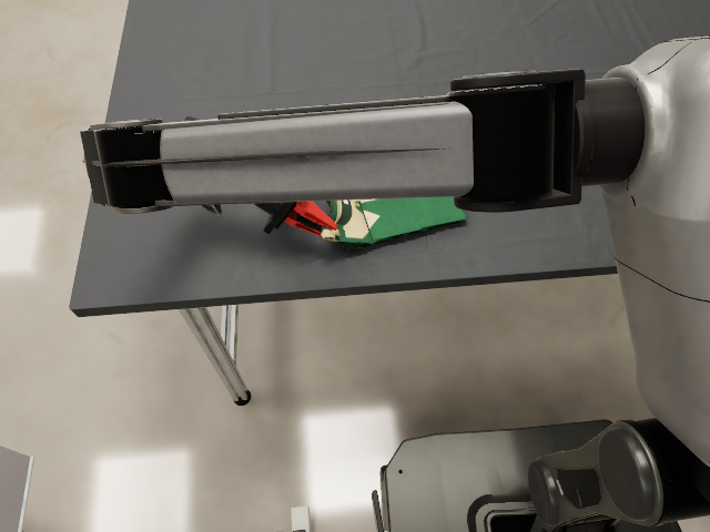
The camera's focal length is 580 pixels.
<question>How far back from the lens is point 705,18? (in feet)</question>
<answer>4.1</answer>
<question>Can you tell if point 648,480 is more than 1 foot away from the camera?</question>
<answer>yes</answer>
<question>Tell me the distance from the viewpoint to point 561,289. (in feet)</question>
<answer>6.4</answer>
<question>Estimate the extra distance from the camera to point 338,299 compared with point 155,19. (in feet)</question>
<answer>2.3</answer>
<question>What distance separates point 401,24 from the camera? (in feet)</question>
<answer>4.0</answer>
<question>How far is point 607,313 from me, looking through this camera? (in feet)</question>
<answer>6.3</answer>
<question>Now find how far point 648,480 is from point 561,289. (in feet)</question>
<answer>4.6</answer>
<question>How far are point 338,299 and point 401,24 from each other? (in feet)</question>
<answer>3.1</answer>
